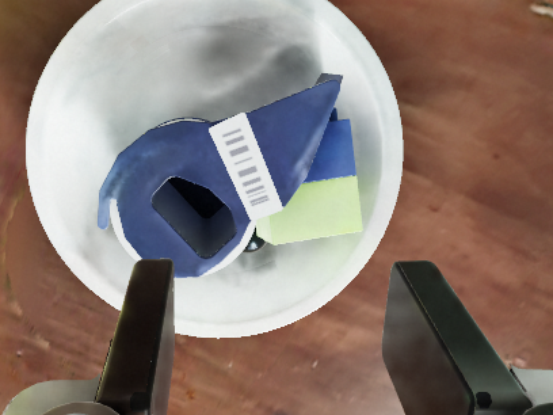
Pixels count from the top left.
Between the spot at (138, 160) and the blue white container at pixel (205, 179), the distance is 2 cm.
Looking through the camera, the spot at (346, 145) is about 20 cm away.
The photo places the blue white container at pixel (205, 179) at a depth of 19 cm.
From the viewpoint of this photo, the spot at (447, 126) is 26 cm away.
